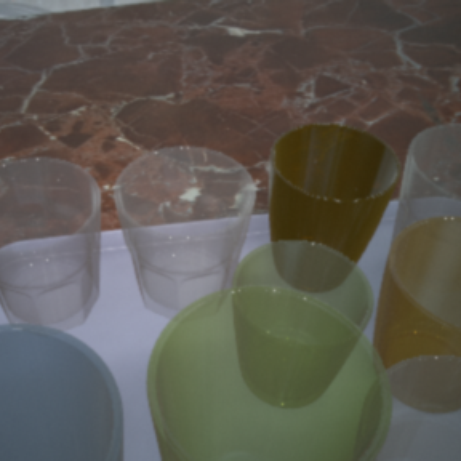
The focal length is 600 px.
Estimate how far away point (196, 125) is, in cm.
56.6
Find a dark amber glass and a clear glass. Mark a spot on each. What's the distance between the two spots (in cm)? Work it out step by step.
Dark amber glass: pixel (325, 186), depth ≈ 42.0 cm
Clear glass: pixel (167, 191), depth ≈ 40.3 cm
Offset across the image ≈ 11.0 cm
Depth offset = 42.0 − 40.3 = 1.7 cm
Distance = √(offset across the image² + depth offset²) = √(11.0² + 1.7²) = 11.1 cm
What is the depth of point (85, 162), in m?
0.528
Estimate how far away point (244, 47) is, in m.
0.674
